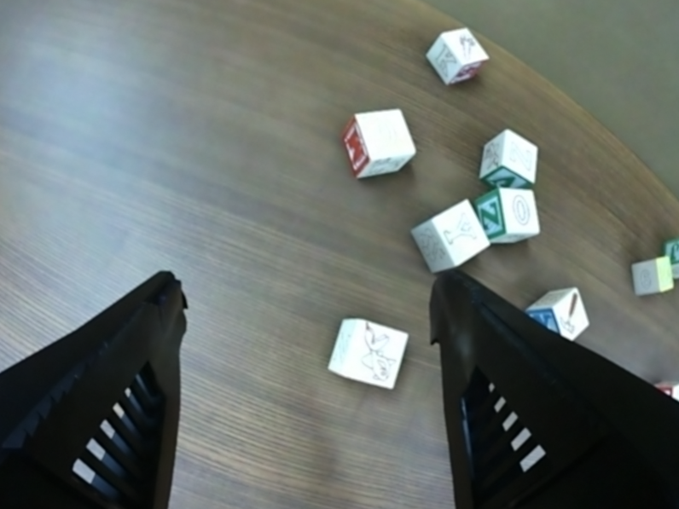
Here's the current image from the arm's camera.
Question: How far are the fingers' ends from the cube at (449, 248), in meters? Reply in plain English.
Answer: The gap is 0.14 m.

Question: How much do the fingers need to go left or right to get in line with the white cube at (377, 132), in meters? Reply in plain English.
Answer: Should be 0.04 m to the right.

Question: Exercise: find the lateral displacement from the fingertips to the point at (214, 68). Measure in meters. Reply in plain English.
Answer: Something like 0.06 m to the left.

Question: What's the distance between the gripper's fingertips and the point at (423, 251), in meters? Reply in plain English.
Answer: roughly 0.16 m

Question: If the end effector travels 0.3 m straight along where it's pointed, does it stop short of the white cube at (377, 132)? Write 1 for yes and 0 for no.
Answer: 0

